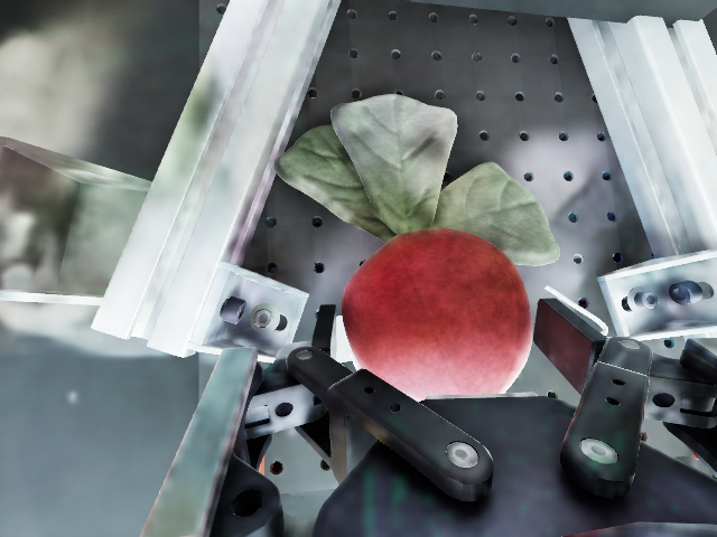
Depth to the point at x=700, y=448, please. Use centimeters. 10.3 cm
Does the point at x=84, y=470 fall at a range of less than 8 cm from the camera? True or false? false
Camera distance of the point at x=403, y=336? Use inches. 5.1 in
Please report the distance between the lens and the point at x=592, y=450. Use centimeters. 7.0 cm
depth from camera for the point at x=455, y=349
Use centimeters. 12.5 cm
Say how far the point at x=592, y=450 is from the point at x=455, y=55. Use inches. 8.8 in
